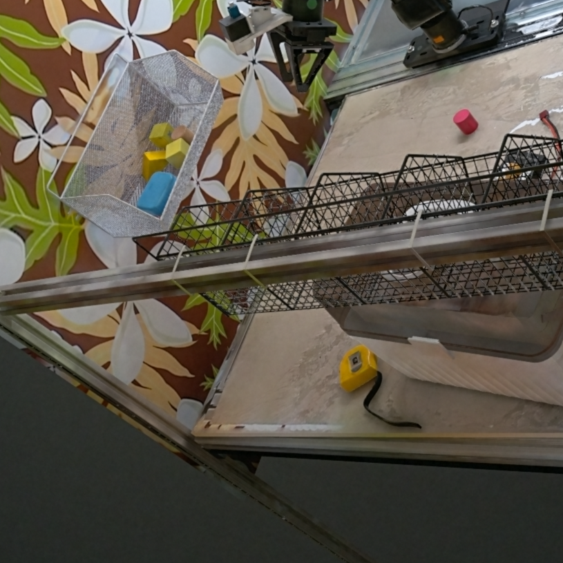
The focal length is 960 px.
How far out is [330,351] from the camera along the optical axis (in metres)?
1.423

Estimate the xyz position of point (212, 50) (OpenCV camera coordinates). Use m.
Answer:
(-0.121, -0.403, 1.665)

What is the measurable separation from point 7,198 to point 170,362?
0.378 meters

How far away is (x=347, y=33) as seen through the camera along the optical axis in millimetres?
1936

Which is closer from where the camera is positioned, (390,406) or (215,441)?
(390,406)

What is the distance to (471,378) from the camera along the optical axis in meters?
1.150

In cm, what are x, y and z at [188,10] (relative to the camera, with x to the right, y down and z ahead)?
(-15.9, -46.2, 162.9)

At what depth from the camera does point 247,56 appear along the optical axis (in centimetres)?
172.6

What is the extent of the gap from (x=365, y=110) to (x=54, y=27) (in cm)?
58.8

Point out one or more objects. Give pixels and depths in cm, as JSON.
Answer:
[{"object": "yellow tape measure", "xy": [353, 373], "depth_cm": 132.8}, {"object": "white mesh basket", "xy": [131, 226], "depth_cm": 144.5}]

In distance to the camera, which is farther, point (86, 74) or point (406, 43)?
point (406, 43)

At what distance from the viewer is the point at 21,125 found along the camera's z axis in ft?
4.592

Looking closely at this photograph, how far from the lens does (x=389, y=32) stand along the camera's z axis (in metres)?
1.861

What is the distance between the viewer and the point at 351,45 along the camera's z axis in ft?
6.321

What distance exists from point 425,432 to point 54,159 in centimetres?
67.3

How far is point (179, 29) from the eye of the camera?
1.613 metres

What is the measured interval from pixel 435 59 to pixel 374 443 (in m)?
0.745

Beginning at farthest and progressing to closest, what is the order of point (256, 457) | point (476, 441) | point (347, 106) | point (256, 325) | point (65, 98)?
point (347, 106)
point (256, 457)
point (256, 325)
point (65, 98)
point (476, 441)
